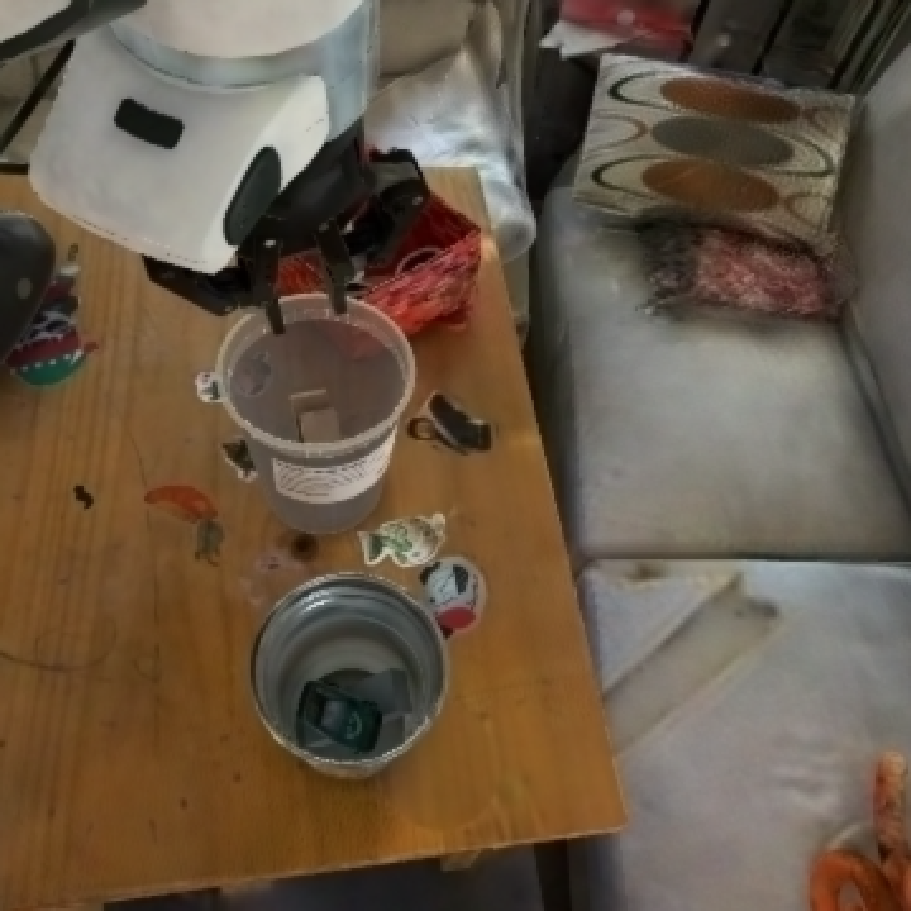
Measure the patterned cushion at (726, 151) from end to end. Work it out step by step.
Physical size ≈ 46.5 cm
Opposite edges: (587, 126), (839, 172)
Size in pixels = √((839 - 587)² + (172 - 126)²) = 256 px
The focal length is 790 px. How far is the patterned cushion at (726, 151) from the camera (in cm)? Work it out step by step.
Distance from the camera = focal length · physical size / size in pixels = 790 · 46.5 / 256 = 143.5 cm
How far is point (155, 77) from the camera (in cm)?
23.7
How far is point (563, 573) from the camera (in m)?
0.565
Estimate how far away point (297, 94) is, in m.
0.238
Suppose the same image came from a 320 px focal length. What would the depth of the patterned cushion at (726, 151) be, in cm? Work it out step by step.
Distance from the camera = focal length · physical size / size in pixels = 320 · 46.5 / 256 = 58.1 cm
